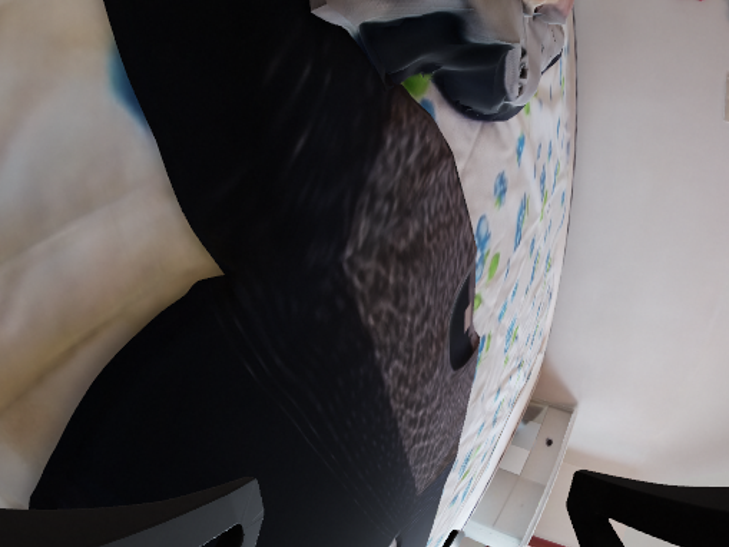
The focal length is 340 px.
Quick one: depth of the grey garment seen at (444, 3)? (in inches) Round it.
6 inches.
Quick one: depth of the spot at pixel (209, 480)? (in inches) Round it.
6 inches.
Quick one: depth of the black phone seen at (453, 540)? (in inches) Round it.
11 inches.
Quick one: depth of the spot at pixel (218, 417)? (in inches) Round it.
6 inches.
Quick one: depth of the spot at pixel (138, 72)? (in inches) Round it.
4 inches.
